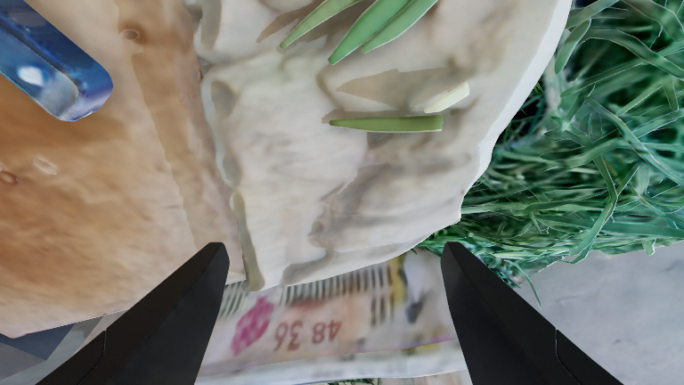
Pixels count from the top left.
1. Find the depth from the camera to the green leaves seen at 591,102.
~24.0 cm
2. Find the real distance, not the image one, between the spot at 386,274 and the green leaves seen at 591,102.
~29.5 cm
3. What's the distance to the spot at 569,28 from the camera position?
~21.8 cm
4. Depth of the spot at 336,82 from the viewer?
~11.2 cm
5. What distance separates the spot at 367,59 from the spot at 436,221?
~9.6 cm
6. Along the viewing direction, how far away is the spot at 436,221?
~16.3 cm
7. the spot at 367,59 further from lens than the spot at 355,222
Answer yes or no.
no
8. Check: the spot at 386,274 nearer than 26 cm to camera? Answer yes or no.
no
